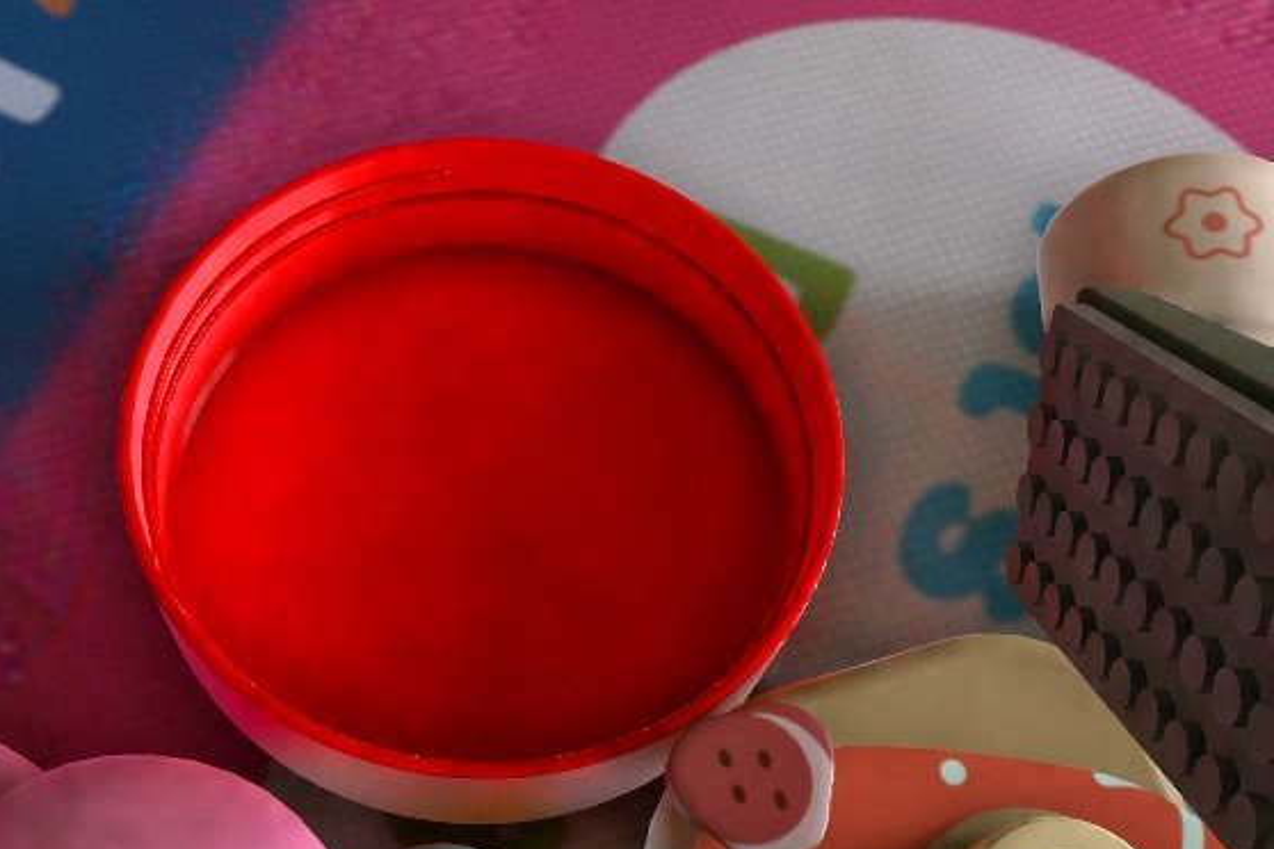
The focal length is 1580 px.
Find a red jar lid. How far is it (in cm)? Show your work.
Position in the image: (530, 599)
Endpoints: (171, 630), (803, 315)
Span in pixels = √((803 - 171)² + (630 - 315)²) = 706 px
Actual span ≈ 6.5 cm
Distance = focal length · actual span / span in pixels = 1580 · 6.5 / 706 = 14.5 cm
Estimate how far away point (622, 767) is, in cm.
13.3
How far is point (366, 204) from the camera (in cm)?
15.8
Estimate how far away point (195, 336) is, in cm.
15.1
